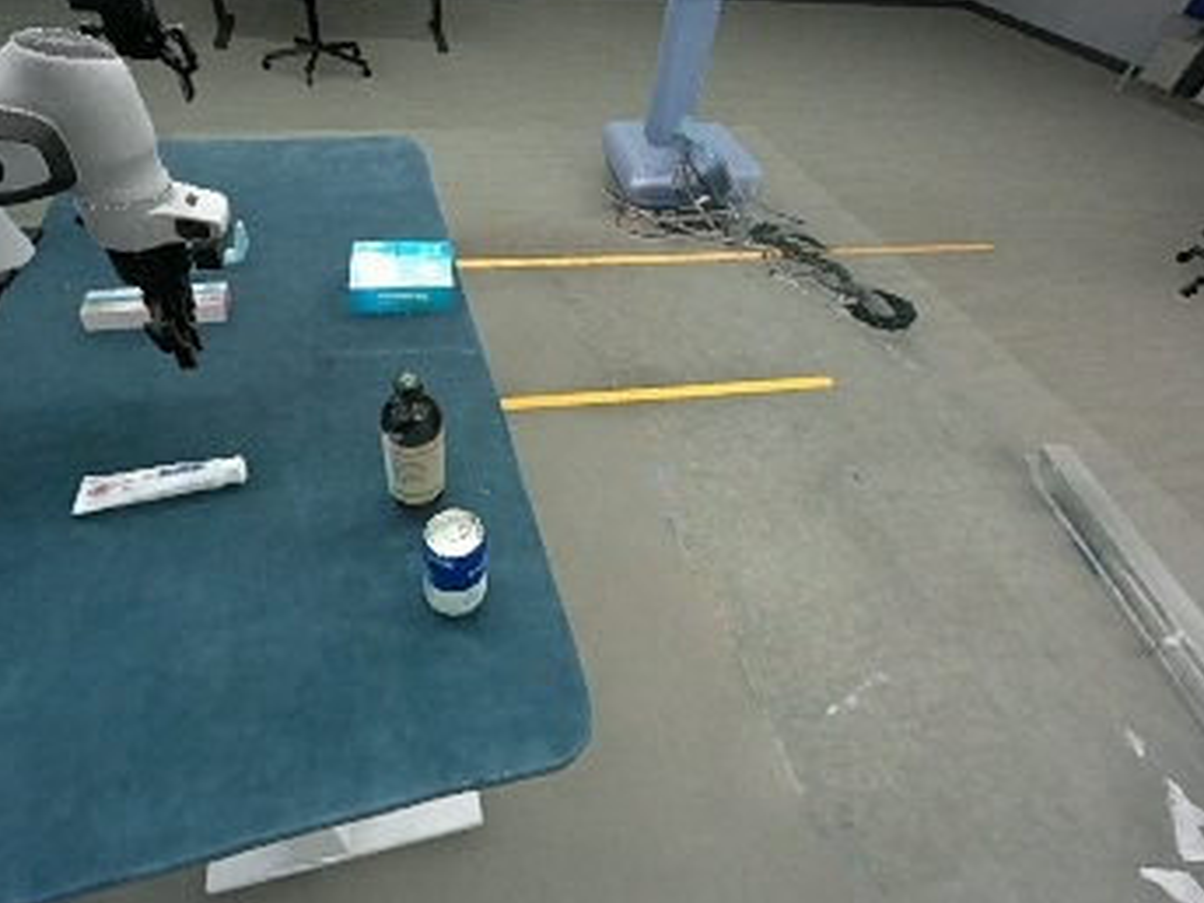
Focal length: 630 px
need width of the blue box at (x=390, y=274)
About 16.1 cm.
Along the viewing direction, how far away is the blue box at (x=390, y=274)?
About 102.4 cm.
